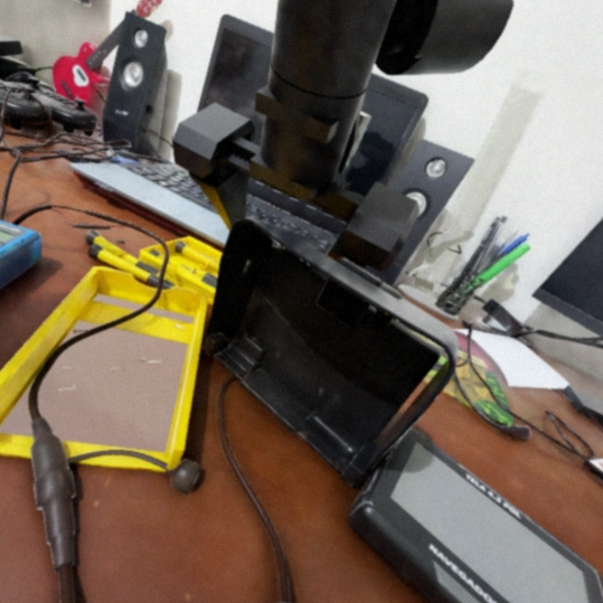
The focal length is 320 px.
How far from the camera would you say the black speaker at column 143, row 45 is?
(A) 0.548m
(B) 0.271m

A

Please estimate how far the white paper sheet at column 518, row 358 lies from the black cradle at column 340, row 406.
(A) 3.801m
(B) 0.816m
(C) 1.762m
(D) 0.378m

D

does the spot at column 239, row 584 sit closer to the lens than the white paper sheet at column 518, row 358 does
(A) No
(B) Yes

B

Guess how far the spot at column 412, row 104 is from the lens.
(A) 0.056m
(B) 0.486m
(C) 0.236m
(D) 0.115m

B

